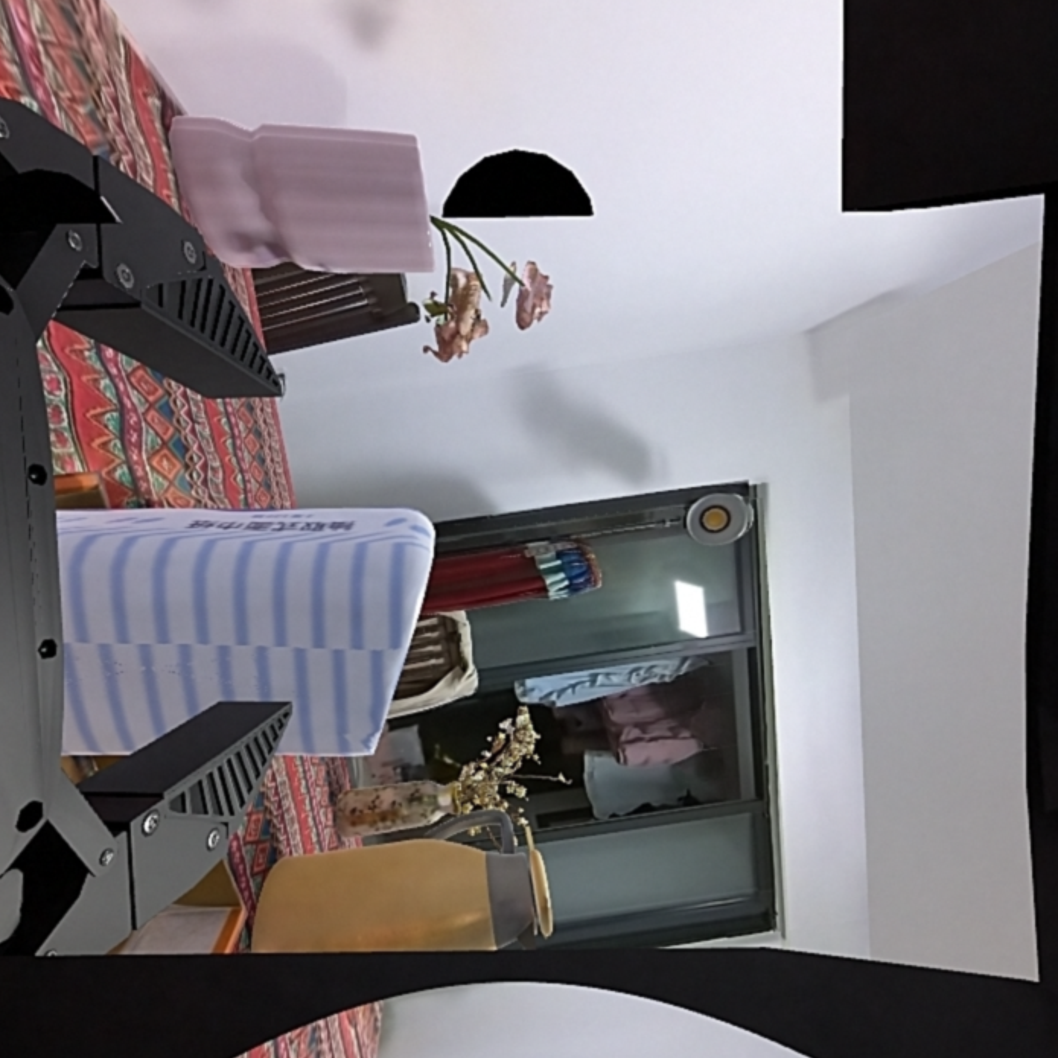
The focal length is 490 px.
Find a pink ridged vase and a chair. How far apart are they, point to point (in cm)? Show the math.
Pink ridged vase: at (321, 224), depth ≈ 56.2 cm
Chair: at (443, 641), depth ≈ 177.4 cm
Gap across the image ≈ 66.7 cm
Depth gap = 177.4 - 56.2 = 121.2 cm
Straight-line distance = sqrt(gap across the image^2 + depth gap^2) = sqrt(66.7^2 + 121.2^2) = 138.3 cm
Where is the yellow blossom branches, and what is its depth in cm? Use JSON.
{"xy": [481, 783], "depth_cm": 80.6}
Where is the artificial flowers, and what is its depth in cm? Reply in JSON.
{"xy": [460, 325], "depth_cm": 73.4}
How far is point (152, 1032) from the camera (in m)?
0.013
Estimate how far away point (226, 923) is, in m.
0.338
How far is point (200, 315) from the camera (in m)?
0.127
